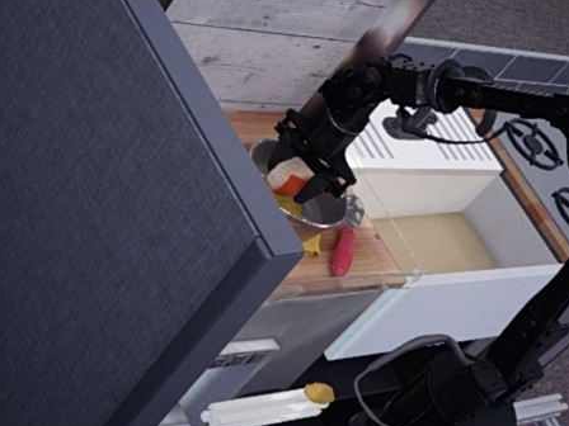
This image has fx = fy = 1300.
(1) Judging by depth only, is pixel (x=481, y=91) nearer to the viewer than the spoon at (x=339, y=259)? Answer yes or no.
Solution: Yes.
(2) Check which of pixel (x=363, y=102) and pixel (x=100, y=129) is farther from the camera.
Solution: pixel (x=363, y=102)
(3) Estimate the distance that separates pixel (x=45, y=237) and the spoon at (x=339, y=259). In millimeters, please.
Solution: 362
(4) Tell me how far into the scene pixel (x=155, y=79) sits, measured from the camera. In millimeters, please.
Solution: 979
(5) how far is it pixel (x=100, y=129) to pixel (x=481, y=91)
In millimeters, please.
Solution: 334
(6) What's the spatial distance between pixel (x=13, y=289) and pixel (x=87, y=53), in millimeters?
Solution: 237
